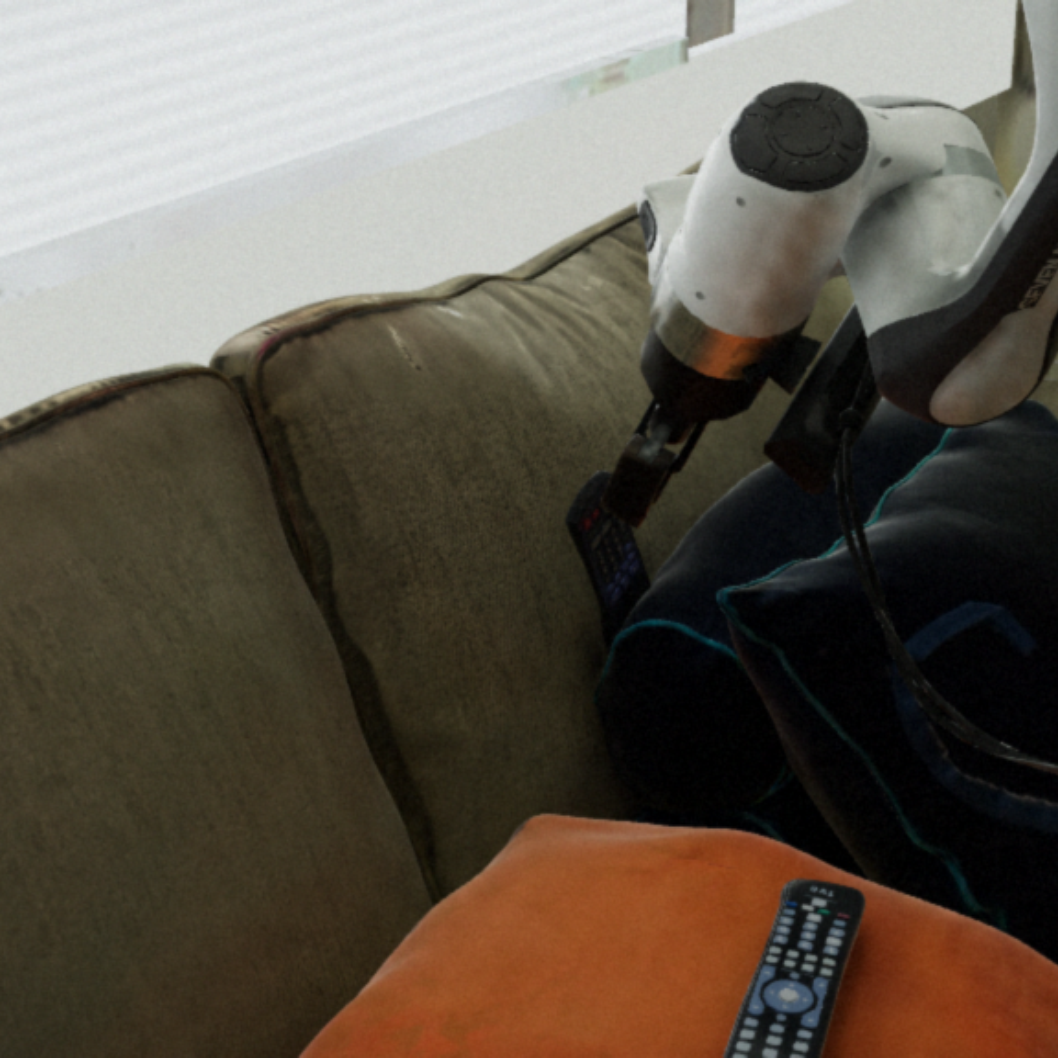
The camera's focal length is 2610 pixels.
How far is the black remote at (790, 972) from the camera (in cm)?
136.7
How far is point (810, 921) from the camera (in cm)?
141.7
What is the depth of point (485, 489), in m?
1.74
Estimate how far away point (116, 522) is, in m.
1.52
